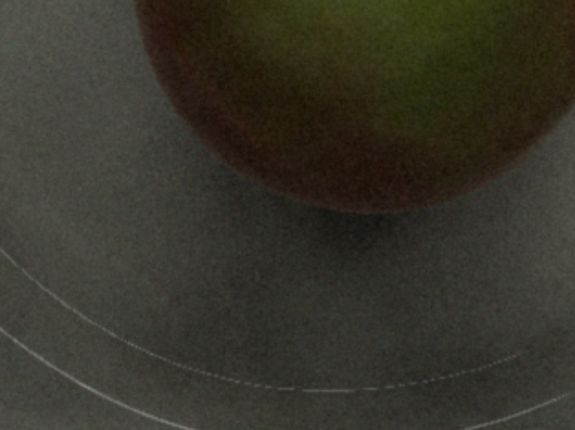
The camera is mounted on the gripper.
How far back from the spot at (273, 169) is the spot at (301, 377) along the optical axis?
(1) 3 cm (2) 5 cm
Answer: 2
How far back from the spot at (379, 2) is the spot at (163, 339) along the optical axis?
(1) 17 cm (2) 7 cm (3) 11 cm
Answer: 2
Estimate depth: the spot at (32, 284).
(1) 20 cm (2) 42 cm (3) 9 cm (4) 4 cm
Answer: 1
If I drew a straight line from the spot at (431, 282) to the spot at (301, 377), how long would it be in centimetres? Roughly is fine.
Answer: 3 cm
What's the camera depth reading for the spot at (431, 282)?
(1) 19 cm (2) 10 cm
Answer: 1
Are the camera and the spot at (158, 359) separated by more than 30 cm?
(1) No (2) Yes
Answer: 1
